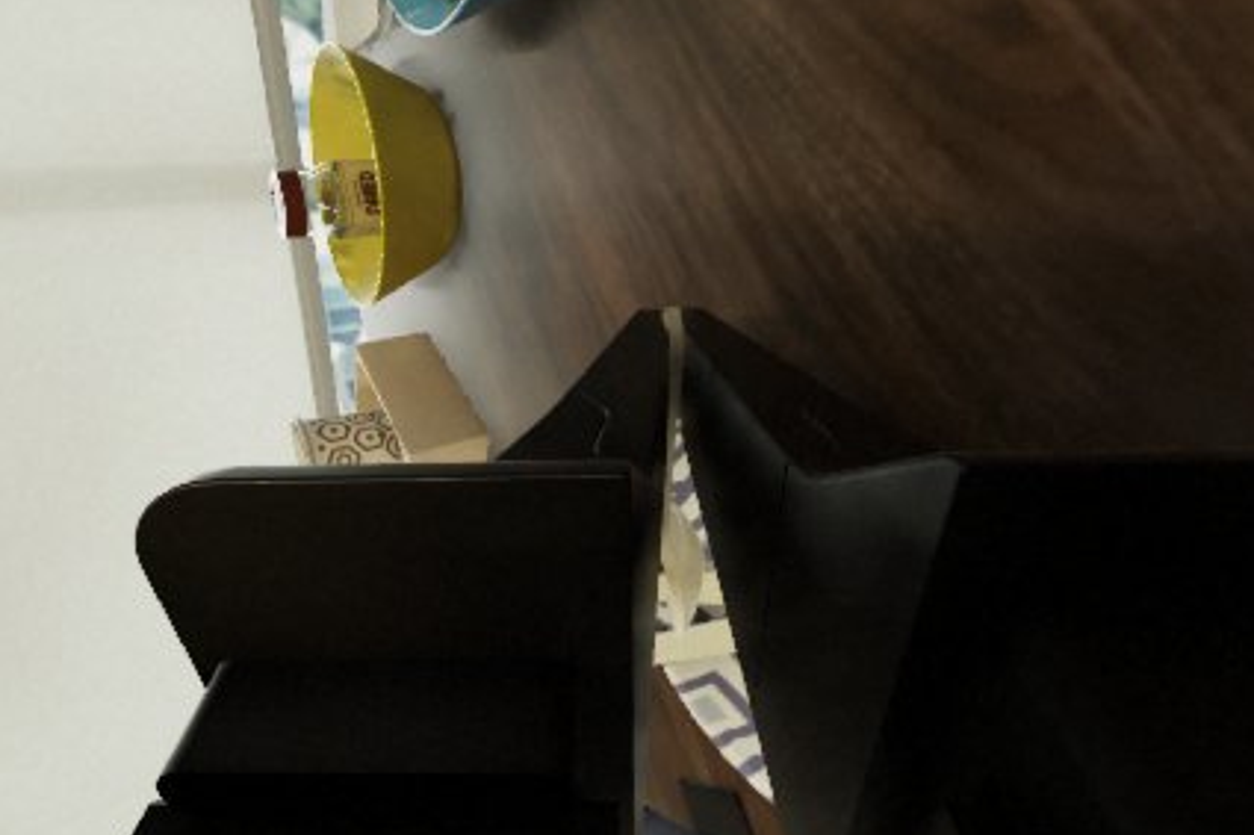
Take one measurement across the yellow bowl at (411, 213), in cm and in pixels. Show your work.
True span ≈ 14.0 cm
Edge pixels: (367, 59), (408, 283)
Span in the image = √((408 - 367)² + (283 - 59)²) = 228 px
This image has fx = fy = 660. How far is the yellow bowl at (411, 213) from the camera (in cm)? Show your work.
Distance = focal length × true span / span in the image = 660 × 14.0 / 228 = 40.5 cm
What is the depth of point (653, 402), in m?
0.07
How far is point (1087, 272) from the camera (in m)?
0.15
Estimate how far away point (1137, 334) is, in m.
0.15
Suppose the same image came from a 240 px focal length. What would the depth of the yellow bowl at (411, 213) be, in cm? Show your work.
Distance = focal length × true span / span in the image = 240 × 14.0 / 228 = 14.7 cm
